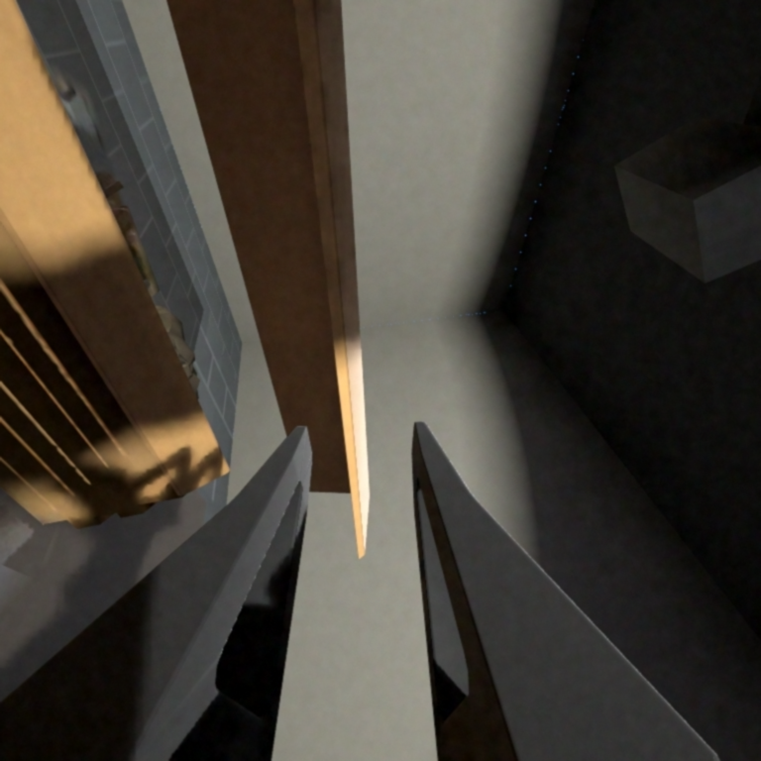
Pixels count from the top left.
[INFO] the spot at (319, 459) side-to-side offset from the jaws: Left: 32 millimeters.
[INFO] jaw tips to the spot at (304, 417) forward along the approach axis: 69 millimeters.
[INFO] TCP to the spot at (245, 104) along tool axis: 69 millimeters.
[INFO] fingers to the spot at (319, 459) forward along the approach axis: 69 millimeters.
